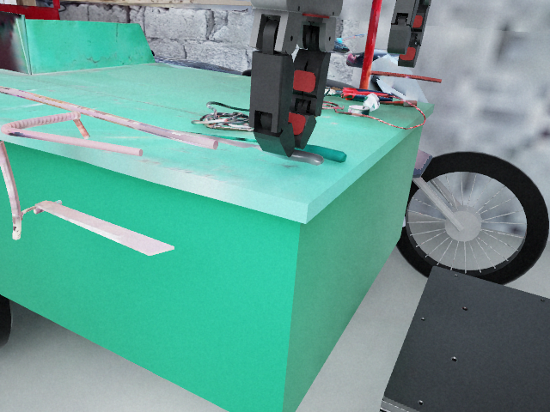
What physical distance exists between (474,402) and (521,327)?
11.29 inches

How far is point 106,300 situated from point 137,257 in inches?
6.00

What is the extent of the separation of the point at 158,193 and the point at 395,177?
2.106 feet

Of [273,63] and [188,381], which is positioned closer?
[273,63]

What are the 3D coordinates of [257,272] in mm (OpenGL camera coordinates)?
(-25, -95, -624)

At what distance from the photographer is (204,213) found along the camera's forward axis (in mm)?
635

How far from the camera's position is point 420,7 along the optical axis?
1.014m

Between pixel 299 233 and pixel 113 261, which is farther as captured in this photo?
pixel 113 261

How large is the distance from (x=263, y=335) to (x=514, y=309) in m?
0.663

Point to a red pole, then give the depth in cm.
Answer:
(375,10), 124.9 cm

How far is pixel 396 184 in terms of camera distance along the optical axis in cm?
112.4

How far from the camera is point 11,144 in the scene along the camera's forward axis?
2.637ft

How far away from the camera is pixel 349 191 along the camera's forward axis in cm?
73.6

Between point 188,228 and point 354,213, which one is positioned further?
point 354,213

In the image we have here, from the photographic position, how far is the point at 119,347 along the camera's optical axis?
0.855 meters

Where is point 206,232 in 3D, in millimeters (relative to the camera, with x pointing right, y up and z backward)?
(-101, -39, -645)

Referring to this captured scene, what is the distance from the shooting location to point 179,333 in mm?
754

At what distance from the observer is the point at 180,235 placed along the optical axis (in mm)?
673
